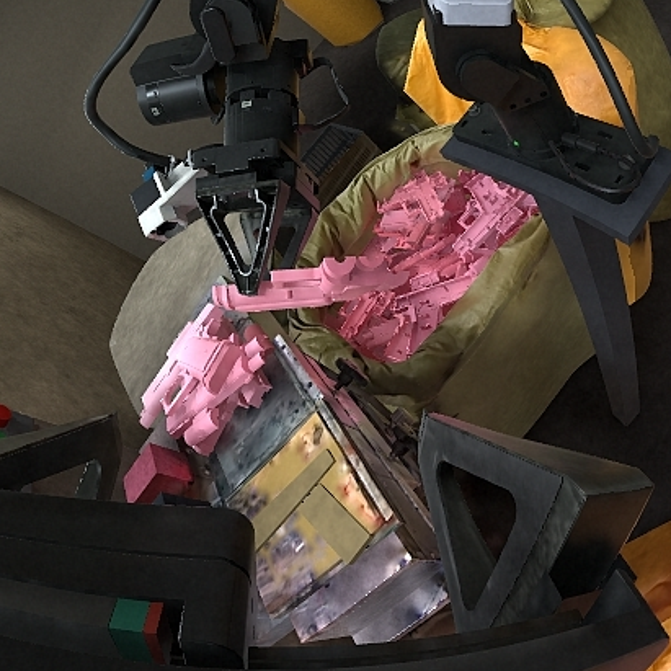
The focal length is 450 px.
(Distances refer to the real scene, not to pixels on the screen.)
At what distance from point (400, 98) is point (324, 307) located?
3.049 feet

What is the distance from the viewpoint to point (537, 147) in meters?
0.330

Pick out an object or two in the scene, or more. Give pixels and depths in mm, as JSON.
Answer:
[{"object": "pink toy gun", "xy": [364, 271], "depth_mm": 239}]

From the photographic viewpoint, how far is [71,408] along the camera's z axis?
1.311 m

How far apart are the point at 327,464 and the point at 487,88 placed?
0.287 m

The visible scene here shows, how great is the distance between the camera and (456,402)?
0.702 metres

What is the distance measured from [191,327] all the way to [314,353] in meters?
0.281

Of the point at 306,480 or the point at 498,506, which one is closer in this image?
the point at 306,480

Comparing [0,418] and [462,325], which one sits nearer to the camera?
[0,418]

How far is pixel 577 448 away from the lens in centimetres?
98.6

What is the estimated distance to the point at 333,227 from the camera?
2.612 ft

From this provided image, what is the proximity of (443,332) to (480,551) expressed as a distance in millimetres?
517

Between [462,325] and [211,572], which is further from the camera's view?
[462,325]

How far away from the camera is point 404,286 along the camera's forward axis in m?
0.962

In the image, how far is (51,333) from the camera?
157.2cm

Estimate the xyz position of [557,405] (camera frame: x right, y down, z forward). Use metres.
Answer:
(0.581, 0.168, 1.064)

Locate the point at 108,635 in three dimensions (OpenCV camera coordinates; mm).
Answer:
(-22, 30, 33)

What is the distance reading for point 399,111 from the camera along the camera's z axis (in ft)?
4.380
